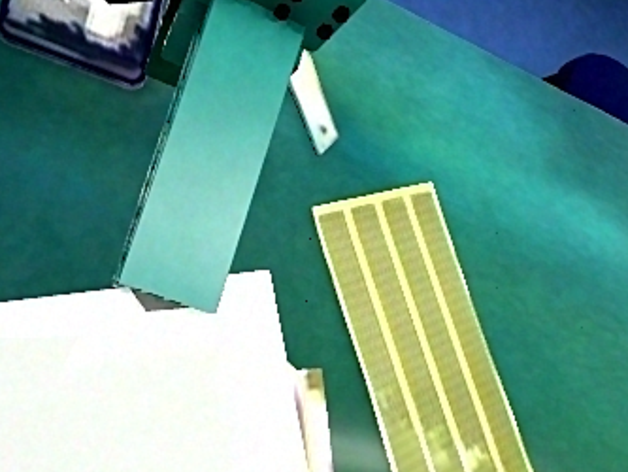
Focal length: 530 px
Question: Distance of the point at 33,357 from the lens?
Answer: 10.7 cm.

Question: What's the range from the camera to the point at 270,110?
Answer: Roughly 13.4 cm from the viewpoint.

Question: Distance between the point at 155,67 and the point at 114,297 please
Answer: Roughly 11.5 cm in a straight line.

Question: At what distance from the camera does the point at 155,67 appear?
Answer: Estimated at 20.0 cm.

